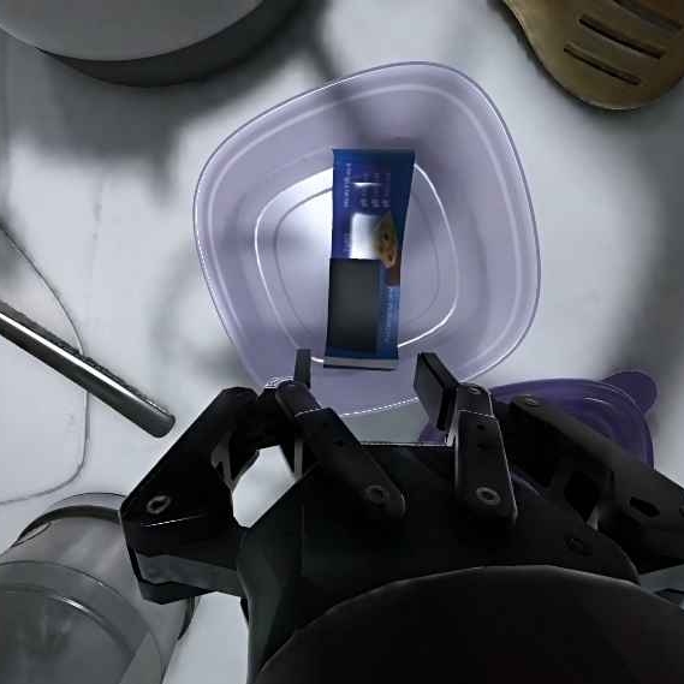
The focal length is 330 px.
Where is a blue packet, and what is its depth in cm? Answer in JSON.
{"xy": [378, 208], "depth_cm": 19.8}
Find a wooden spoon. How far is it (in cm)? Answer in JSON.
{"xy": [548, 37], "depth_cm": 18.7}
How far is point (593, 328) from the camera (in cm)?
22.5
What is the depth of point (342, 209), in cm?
20.0
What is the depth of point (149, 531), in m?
0.069
